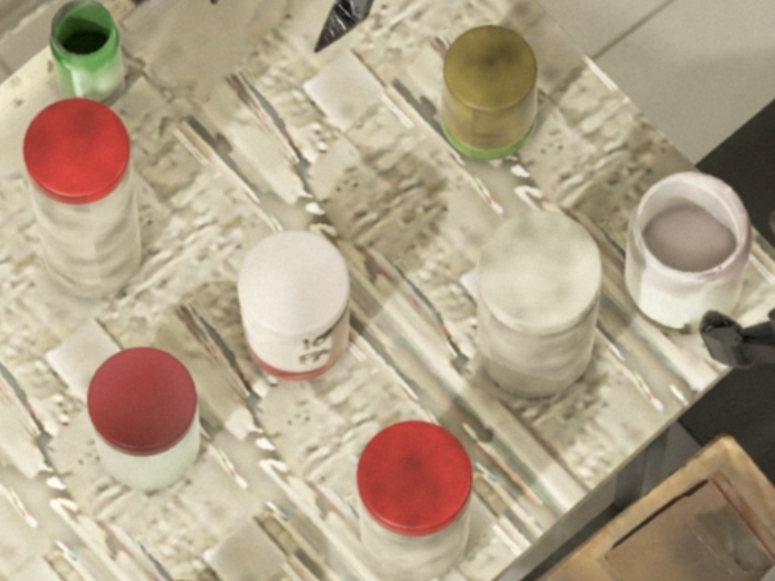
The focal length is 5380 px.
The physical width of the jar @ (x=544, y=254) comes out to 0.1 m.
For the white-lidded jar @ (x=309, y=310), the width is 0.1 m.
